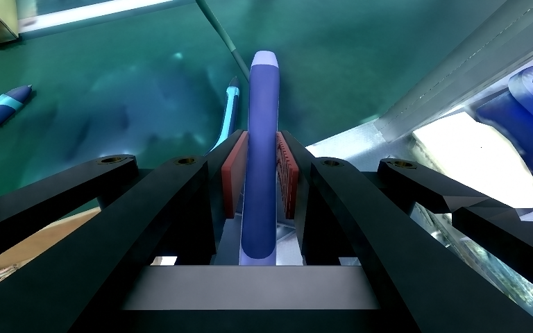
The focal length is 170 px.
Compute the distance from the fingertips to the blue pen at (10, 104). Approximately 40.1 cm
